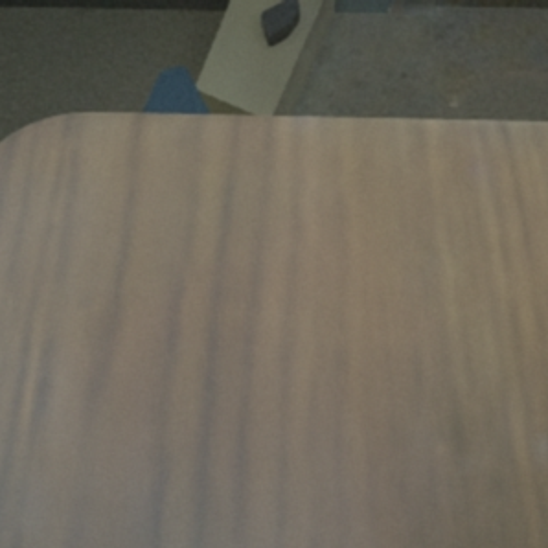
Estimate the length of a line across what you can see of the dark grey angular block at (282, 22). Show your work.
Actual size ~ 6.2 cm
Opposite edges: (261, 22), (297, 22)
Size in pixels = 297 - 261 = 36 px
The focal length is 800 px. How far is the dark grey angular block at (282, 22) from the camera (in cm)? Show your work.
Distance from the camera = focal length * actual size / size in pixels = 800 * 6.2 / 36 = 137.8 cm
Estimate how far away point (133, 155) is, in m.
0.22
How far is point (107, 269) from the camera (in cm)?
20.2
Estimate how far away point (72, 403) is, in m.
0.18
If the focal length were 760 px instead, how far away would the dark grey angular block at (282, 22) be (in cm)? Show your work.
Distance from the camera = focal length * actual size / size in pixels = 760 * 6.2 / 36 = 130.9 cm
